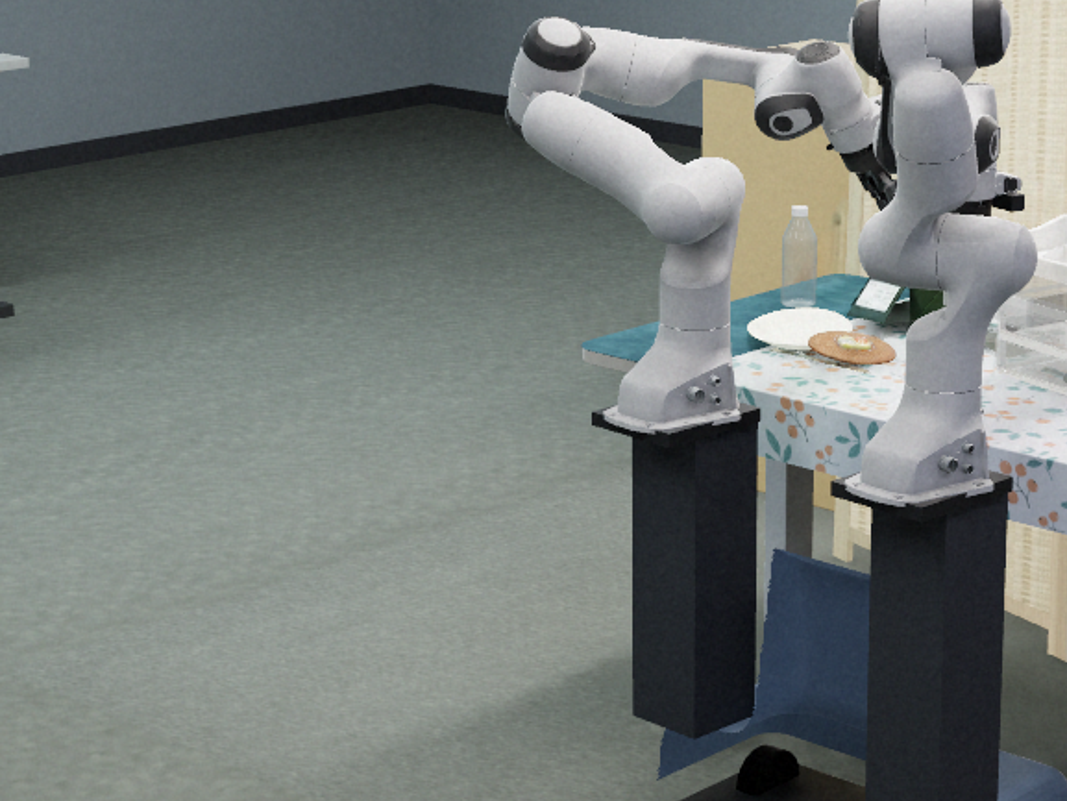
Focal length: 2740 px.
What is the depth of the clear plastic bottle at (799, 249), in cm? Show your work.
Real size ≈ 16.5 cm
Opposite edges: (799, 216), (799, 307)
Apparent size = 307 − 216 = 91 px
Distance from the camera = focal length × real size ÷ apparent size = 2740 × 16.5 ÷ 91 = 496.8 cm
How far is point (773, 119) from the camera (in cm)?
438.6
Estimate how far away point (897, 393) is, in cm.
444.5
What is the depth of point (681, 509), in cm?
426.4
